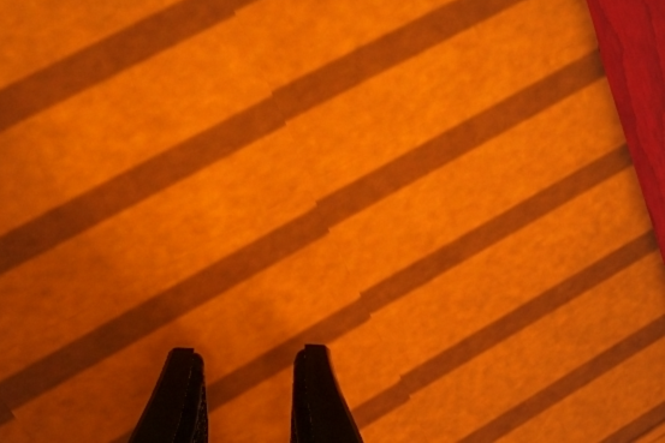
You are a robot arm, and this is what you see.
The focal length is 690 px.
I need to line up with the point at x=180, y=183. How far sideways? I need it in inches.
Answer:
0.6 inches left, more or less.
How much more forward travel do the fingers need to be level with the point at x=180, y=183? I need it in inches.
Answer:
Something like 1.5 inches.
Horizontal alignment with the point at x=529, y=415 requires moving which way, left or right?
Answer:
My answer: right.
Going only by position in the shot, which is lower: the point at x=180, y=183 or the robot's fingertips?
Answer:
The robot's fingertips are lower in the shot.
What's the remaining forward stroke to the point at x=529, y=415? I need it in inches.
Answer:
1.2 inches more.
